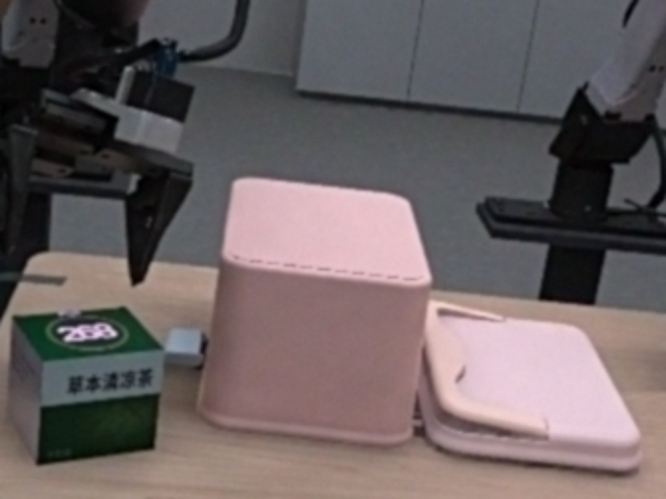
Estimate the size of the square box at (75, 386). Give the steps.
Real span ≈ 10.8 cm
Opposite edges: (8, 391), (160, 380)
Span in pixels = √((160 - 8)² + (391 - 380)²) = 152 px
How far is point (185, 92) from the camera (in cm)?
75.0
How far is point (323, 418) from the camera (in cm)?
87.5
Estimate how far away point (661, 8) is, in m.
1.229
